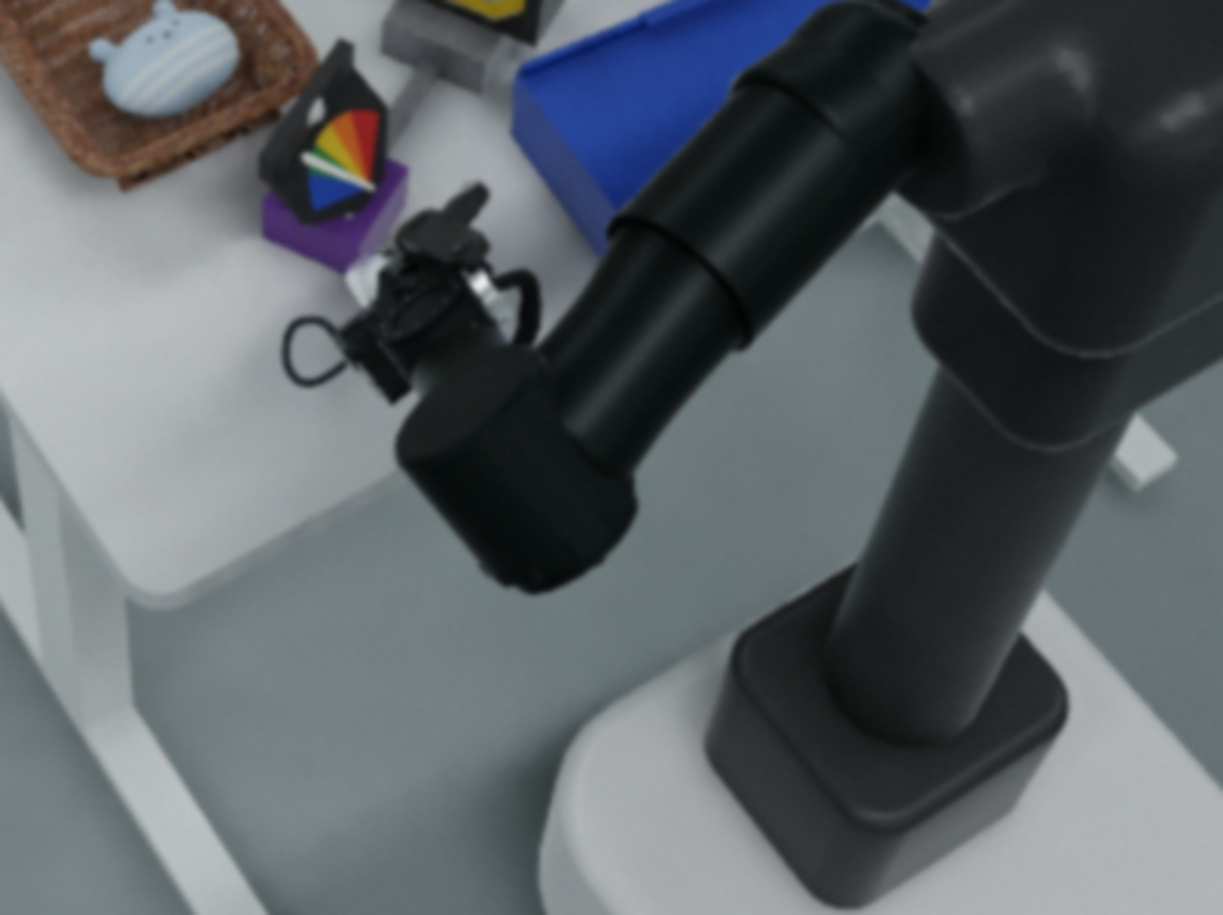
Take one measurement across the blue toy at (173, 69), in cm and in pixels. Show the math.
Real size: about 7.0 cm
Endpoints: (144, 24), (197, 106)
Size in the image = sqrt((197 - 144)^2 + (106 - 24)^2) = 98 px
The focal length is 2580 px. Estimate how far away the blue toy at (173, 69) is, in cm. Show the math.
Depth = focal length * real size / size in the image = 2580 * 7.0 / 98 = 184.3 cm
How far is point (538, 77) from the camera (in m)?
1.811
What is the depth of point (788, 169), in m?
1.222
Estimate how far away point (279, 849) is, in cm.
237.0
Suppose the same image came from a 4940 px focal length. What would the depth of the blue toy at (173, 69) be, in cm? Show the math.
Depth = focal length * real size / size in the image = 4940 * 7.0 / 98 = 352.9 cm
